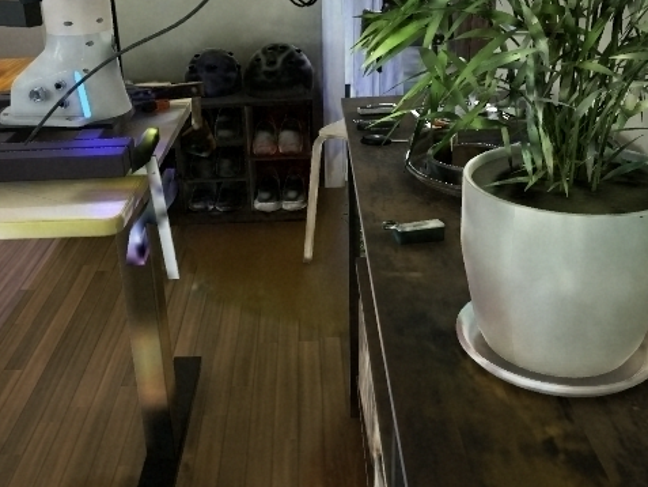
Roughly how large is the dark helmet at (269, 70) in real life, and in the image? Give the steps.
Real size ≈ 24.1 cm
Edges: (244, 70), (312, 70)
Apparent size = 312 − 244 = 68 px
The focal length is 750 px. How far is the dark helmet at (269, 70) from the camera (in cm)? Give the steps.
Distance from the camera = focal length × real size / apparent size = 750 × 24.1 / 68 = 265.8 cm
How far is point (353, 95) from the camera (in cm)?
315.5
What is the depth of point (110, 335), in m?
2.164
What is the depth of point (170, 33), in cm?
291.5
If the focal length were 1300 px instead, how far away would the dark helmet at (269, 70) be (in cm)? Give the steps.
Distance from the camera = focal length × real size / apparent size = 1300 × 24.1 / 68 = 460.7 cm
